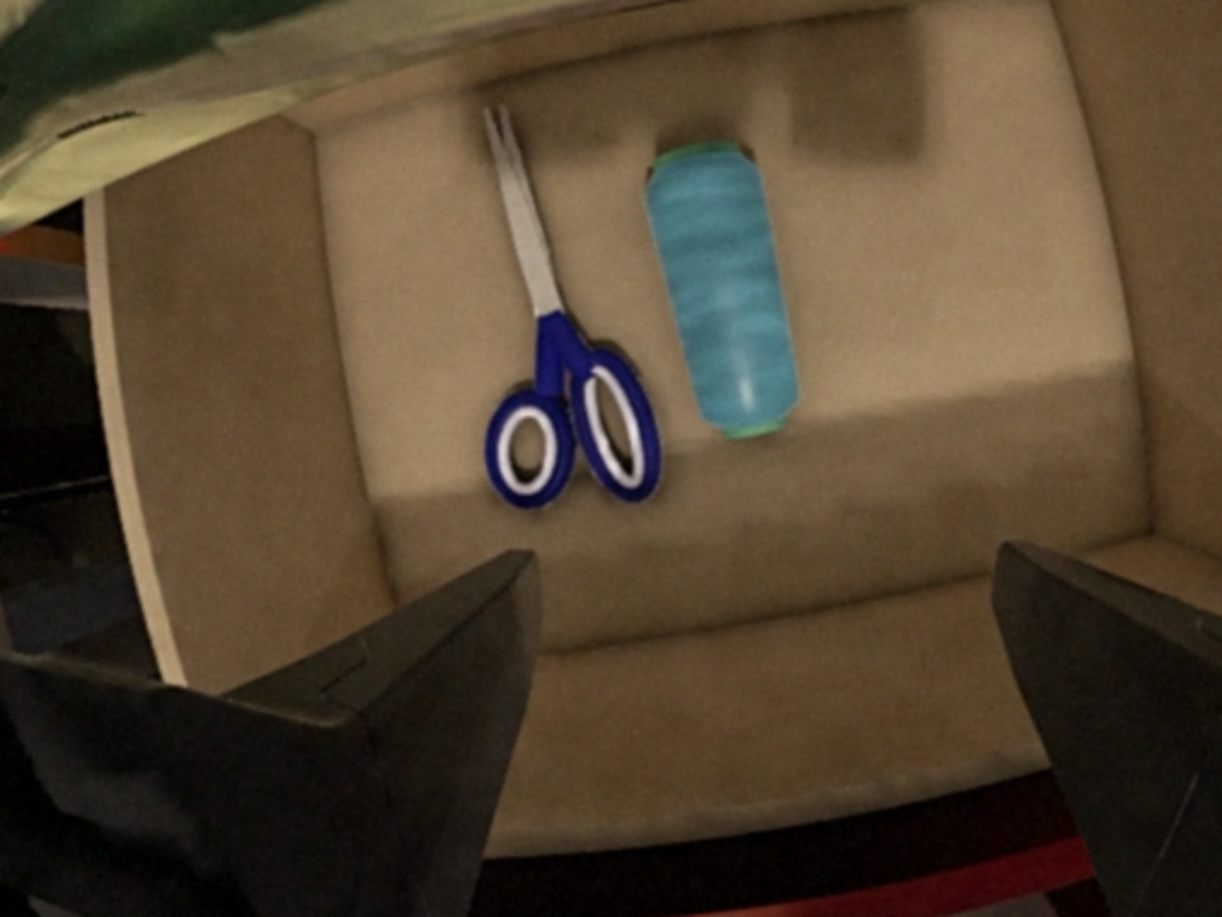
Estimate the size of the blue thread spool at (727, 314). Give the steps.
Real span: about 12.1 cm
Edges: (694, 145), (752, 435)
Apparent span = sqrt((752 - 694)^2 + (435 - 145)^2) = 296 px
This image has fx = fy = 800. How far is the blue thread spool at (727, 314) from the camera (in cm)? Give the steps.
Distance from the camera = focal length * real span / apparent span = 800 * 12.1 / 296 = 32.7 cm
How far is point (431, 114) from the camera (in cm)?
35.7
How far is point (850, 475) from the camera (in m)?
0.36
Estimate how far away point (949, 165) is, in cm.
35.0
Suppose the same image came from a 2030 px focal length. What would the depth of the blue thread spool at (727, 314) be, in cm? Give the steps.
Distance from the camera = focal length * real span / apparent span = 2030 * 12.1 / 296 = 83.0 cm
